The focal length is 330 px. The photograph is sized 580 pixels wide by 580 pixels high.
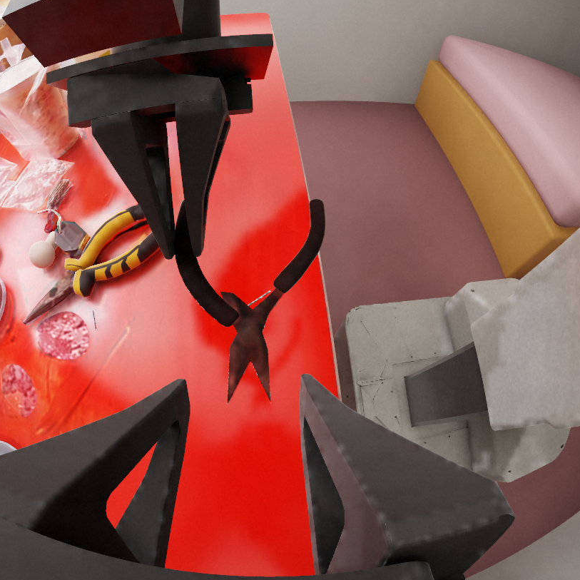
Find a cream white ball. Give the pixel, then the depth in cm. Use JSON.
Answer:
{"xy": [41, 251], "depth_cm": 24.9}

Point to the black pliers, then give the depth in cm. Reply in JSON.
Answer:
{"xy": [246, 352], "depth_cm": 15.2}

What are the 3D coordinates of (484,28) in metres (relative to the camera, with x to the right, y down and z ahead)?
(1.027, -1.298, 1.126)

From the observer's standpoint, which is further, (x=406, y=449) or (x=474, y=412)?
(x=474, y=412)

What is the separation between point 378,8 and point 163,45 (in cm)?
155.9

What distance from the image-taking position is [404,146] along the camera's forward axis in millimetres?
1428

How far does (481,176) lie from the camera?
3.892 feet

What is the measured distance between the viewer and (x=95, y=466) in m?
0.045

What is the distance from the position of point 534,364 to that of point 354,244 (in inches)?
35.64

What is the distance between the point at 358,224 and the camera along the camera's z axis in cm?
121.5

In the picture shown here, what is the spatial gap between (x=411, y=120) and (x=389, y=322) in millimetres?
1275

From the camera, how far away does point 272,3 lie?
3.353ft

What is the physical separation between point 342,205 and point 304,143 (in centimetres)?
38.4

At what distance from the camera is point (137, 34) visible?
6.1cm

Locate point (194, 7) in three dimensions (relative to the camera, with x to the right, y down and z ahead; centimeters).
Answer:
(-4.0, -12.4, 10.5)

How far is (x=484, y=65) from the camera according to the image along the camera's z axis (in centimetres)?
100.9

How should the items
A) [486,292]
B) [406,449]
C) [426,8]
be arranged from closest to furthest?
[406,449]
[486,292]
[426,8]

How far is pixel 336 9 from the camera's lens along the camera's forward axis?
1.072 m

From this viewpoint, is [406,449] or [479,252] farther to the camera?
[479,252]
